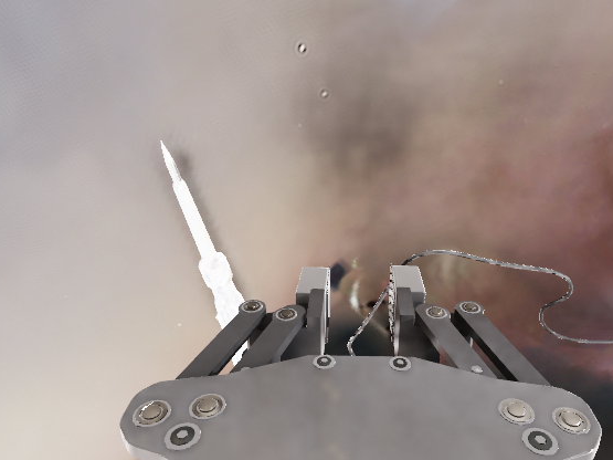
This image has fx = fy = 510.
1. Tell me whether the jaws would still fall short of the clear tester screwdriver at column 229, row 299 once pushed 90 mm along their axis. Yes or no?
no
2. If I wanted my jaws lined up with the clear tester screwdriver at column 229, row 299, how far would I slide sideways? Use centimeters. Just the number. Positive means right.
-5.5
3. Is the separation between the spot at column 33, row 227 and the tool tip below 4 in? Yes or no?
no
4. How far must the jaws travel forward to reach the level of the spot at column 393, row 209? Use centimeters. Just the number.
4.9
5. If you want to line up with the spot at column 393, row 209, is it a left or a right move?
right
